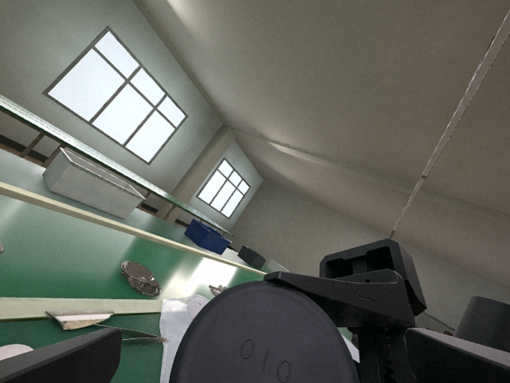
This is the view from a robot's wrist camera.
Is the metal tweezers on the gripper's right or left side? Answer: left
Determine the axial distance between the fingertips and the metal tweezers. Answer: 32.9 cm
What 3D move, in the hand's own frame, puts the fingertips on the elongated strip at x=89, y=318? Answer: left by 25.3 cm, down by 11.0 cm, forward by 27.8 cm
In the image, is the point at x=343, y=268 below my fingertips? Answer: no
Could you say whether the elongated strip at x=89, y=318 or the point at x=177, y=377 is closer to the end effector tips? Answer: the point at x=177, y=377
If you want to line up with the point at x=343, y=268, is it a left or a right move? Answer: right
